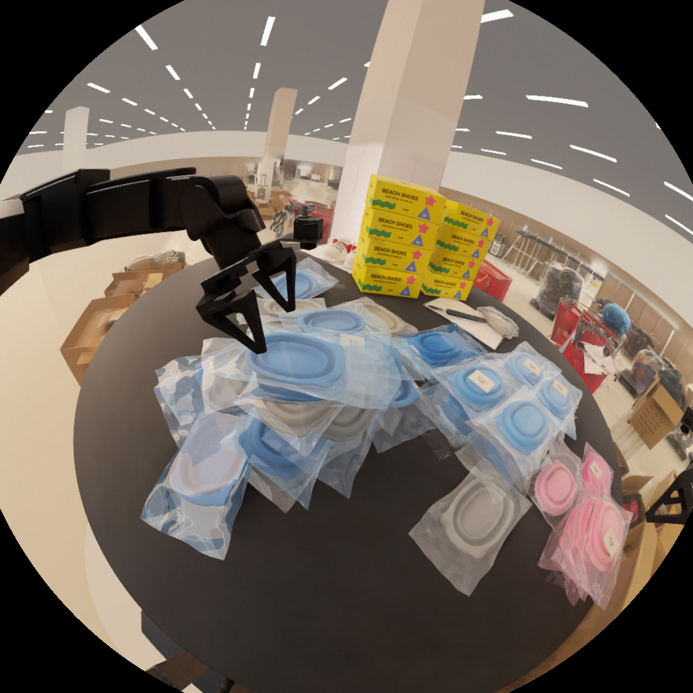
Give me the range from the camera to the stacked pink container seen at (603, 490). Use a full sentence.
Along the camera's viewing axis, the stacked pink container seen at (603, 490) is 24.5 centimeters out.

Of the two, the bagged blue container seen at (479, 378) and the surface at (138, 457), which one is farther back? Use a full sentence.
For the bagged blue container seen at (479, 378) versus the surface at (138, 457), the deeper object is the bagged blue container seen at (479, 378).

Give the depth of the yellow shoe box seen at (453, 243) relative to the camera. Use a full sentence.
The yellow shoe box seen at (453, 243) lies at roughly 76.4 centimeters from the camera.

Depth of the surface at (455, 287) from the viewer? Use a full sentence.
Looking through the camera, the surface at (455, 287) is about 87.3 centimeters away.

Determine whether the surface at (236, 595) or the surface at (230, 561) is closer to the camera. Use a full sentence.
Comparing the surface at (236, 595) with the surface at (230, 561), the nearer to the camera is the surface at (236, 595).

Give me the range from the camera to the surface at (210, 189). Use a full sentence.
In this image, the depth of the surface at (210, 189) is roughly 20.8 centimeters.

